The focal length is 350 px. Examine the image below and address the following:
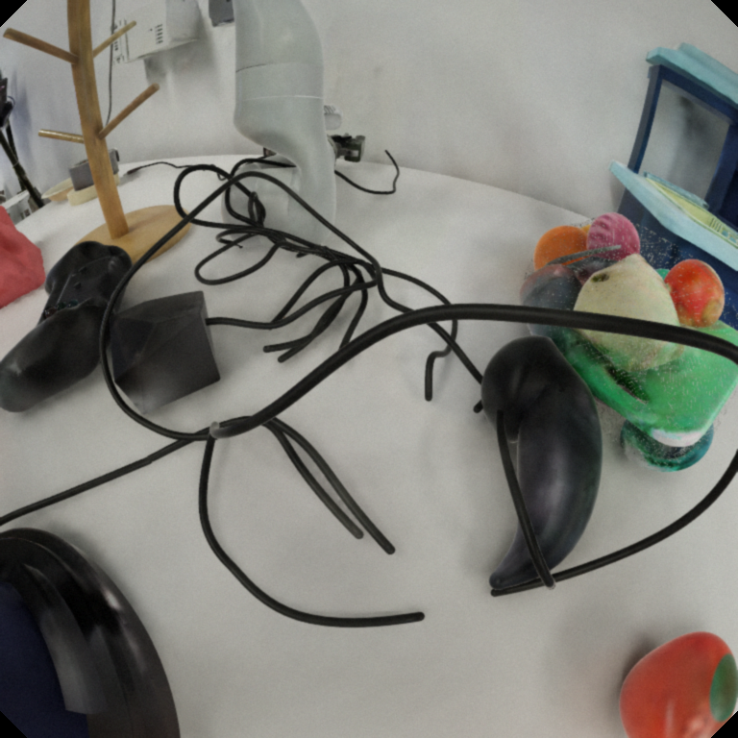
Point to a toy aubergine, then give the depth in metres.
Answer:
[555, 495], 0.114 metres

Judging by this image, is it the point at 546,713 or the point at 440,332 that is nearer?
the point at 546,713

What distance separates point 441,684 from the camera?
9.0 cm

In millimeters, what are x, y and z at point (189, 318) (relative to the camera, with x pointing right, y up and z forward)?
(-87, 24, 152)

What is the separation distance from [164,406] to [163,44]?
695mm

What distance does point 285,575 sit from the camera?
119 millimetres

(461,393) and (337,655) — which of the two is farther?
(461,393)

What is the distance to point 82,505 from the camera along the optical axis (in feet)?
0.405

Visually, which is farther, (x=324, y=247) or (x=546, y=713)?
(x=324, y=247)

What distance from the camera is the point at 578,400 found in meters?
0.130

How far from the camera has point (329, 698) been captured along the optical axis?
0.281 feet

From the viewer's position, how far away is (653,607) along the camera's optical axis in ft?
0.325

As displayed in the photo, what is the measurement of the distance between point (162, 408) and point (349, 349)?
136 mm

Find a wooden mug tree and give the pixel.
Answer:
(132, 234)

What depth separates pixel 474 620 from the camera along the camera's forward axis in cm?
10.8

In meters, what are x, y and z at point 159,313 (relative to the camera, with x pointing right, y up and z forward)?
(-0.106, 0.028, 0.152)

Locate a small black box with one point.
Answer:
(158, 331)

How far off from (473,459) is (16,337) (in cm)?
38.4

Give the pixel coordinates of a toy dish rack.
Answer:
[697, 213]

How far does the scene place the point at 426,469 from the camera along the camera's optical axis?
155mm

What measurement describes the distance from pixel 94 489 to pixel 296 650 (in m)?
0.125
